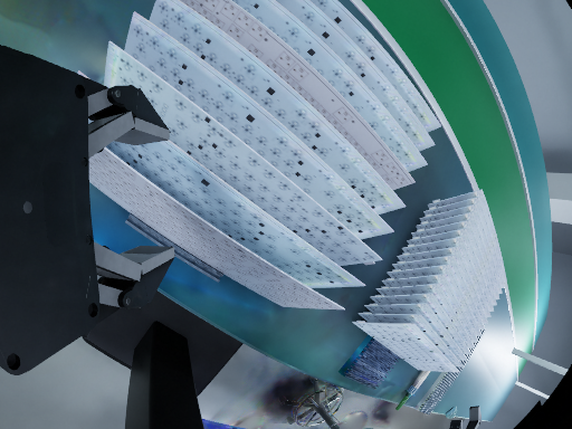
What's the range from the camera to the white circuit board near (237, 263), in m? 0.276 m.
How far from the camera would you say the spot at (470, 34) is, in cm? 60.0 cm.
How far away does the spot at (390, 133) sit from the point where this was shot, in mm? 308 mm.
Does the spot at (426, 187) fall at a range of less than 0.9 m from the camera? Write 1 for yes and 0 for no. 1
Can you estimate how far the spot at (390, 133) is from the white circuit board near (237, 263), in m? 0.246 m.
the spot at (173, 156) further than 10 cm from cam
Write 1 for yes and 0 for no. 1
